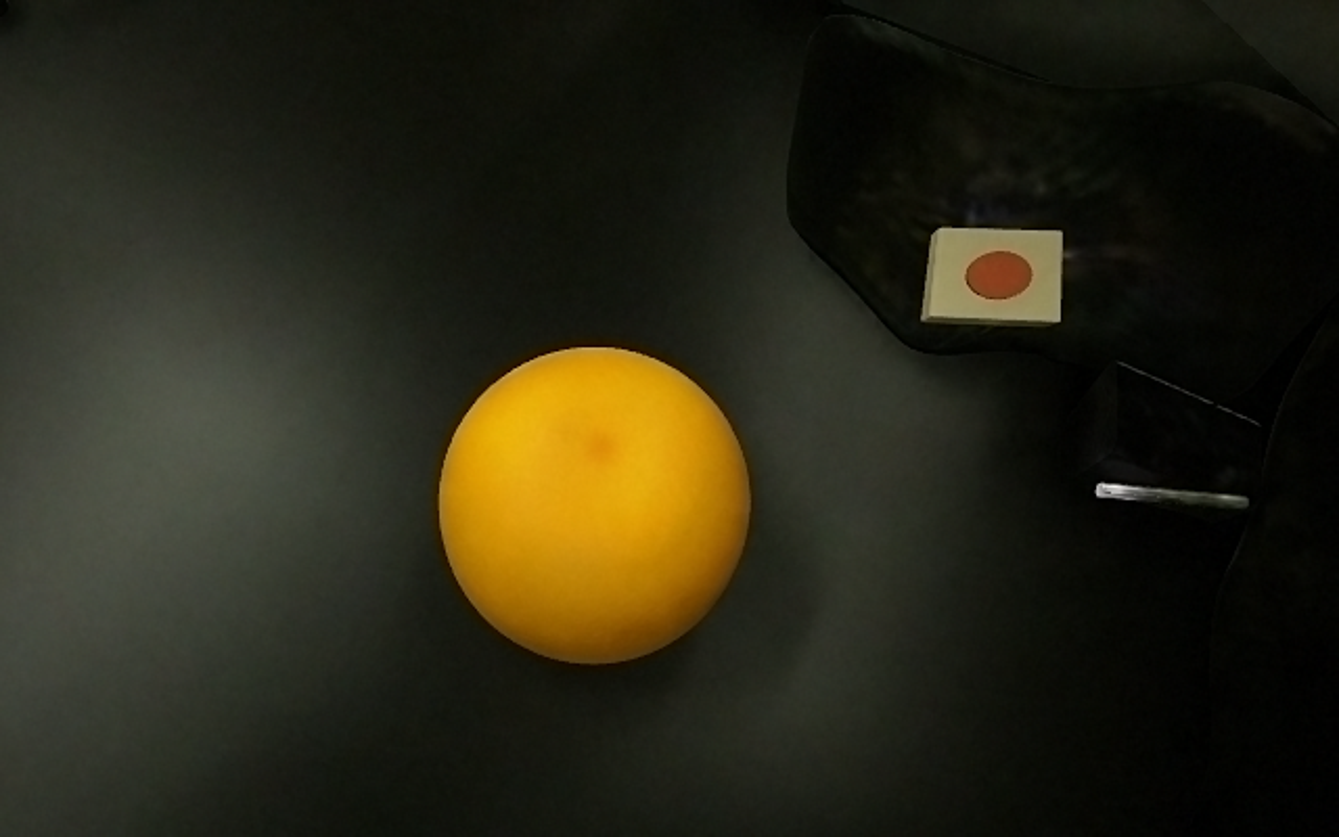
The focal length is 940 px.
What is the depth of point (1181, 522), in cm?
28.2
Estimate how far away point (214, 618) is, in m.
0.24
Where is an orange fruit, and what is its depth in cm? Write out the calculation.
Position in the image: (553, 526)
Endpoints: (595, 347), (595, 663)
Size in the image = 663 - 347 = 316 px
True size ≈ 7.4 cm
Distance = focal length · true size / size in the image = 940 · 7.4 / 316 = 22.0 cm
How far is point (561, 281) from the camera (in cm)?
30.1
